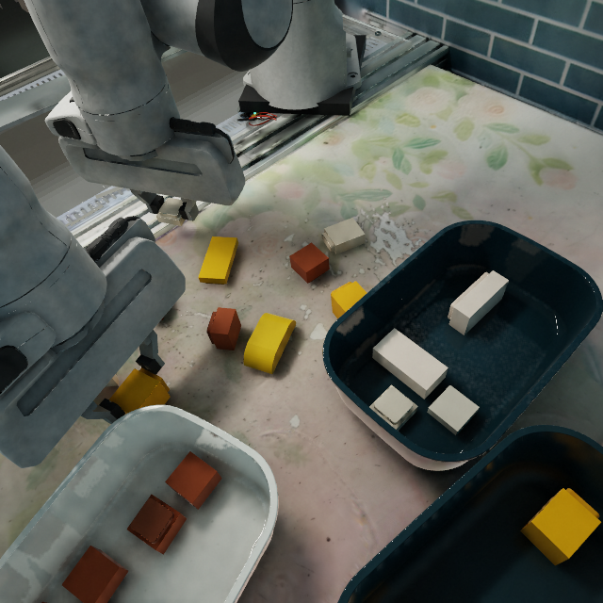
### whats closer to the camera the yellow toy brick at 556,524 or pixel 433,59
The yellow toy brick at 556,524.

### whats closer to the camera pixel 382,161 or the reddish brown toy brick at 184,480
The reddish brown toy brick at 184,480.

### whats closer to the camera pixel 175,223 or pixel 111,310
Pixel 111,310.

